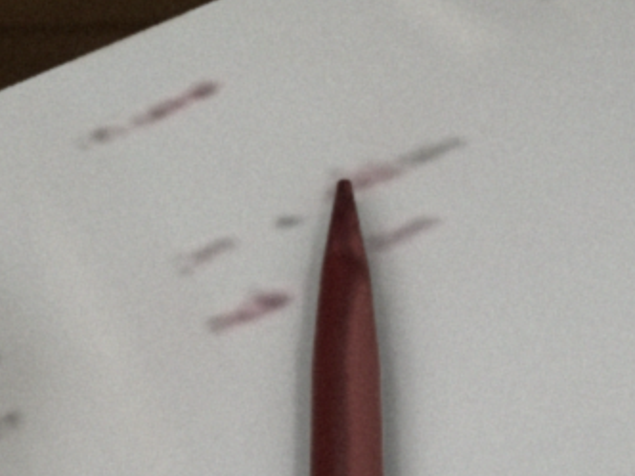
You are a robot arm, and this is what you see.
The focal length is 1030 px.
[INFO] depth of the surface at (427, 406): 0.135 m.
[INFO] front-most of the surface at (582, 398), the surface at (241, 159): The surface at (582, 398).
[INFO] the surface at (494, 259) camera range: 0.147 m.
